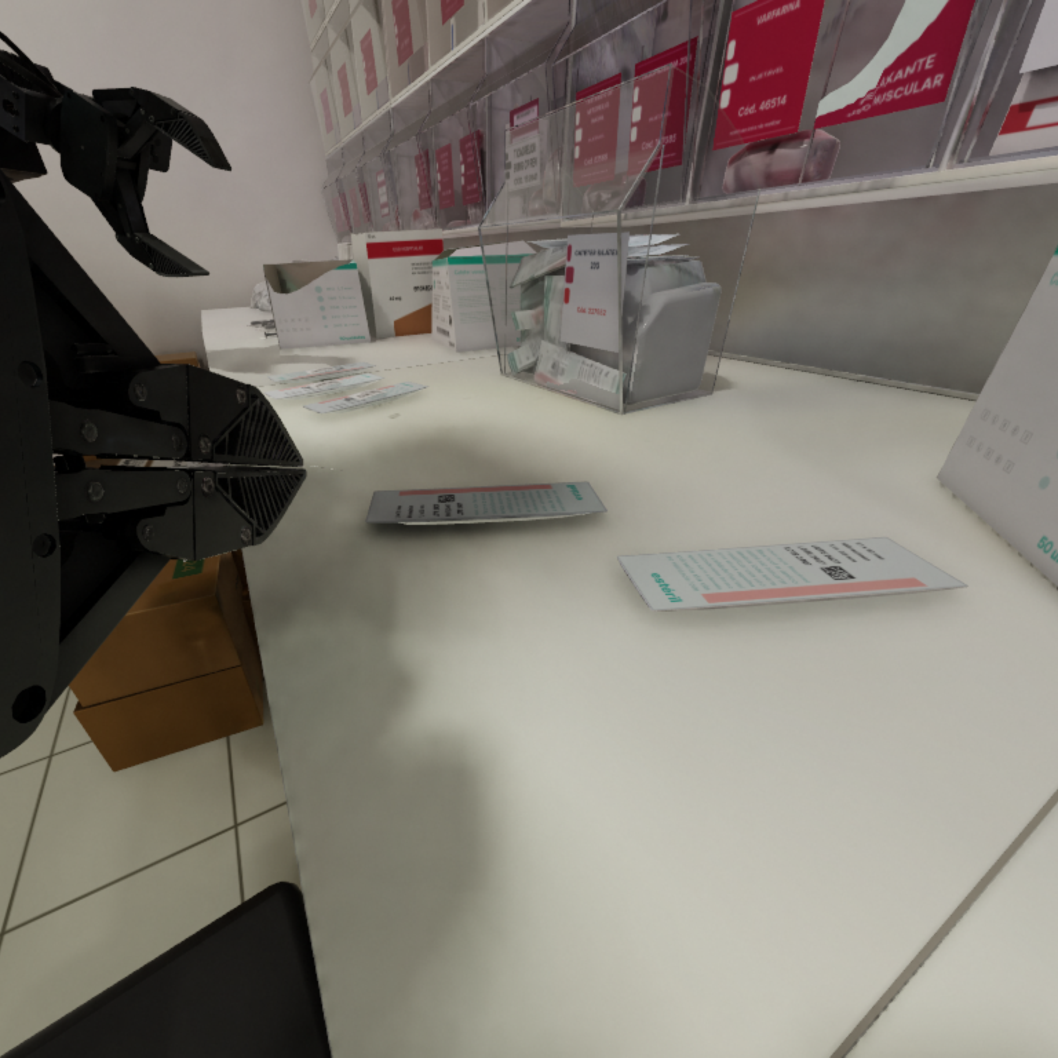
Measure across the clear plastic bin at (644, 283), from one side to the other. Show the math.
Actual size: about 23.4 cm
Opposite edges: (492, 202), (743, 262)
Apparent size = sqrt((743 - 492)^2 + (262 - 202)^2) = 258 px
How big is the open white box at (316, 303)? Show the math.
Actual size: about 14.3 cm
Opposite edges: (271, 307), (363, 299)
Apparent size = sqrt((363 - 271)^2 + (307 - 299)^2) = 92 px
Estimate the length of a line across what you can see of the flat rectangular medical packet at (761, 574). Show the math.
Actual size: about 12.5 cm
Opposite edges: (633, 584), (932, 563)
Apparent size = sqrt((932 - 633)^2 + (584 - 563)^2) = 300 px
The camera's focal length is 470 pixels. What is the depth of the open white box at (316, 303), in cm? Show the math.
Distance = focal length * actual size / apparent size = 470 * 14.3 / 92 = 73.1 cm
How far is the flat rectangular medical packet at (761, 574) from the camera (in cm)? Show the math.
Distance = focal length * actual size / apparent size = 470 * 12.5 / 300 = 19.6 cm
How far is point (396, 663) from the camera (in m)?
0.166
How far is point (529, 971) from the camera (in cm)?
9.3
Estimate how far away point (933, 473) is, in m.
0.285
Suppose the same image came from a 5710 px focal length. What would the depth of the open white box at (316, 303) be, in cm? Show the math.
Distance = focal length * actual size / apparent size = 5710 * 14.3 / 92 = 887.5 cm
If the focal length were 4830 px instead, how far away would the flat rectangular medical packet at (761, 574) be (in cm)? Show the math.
Distance = focal length * actual size / apparent size = 4830 * 12.5 / 300 = 201.2 cm
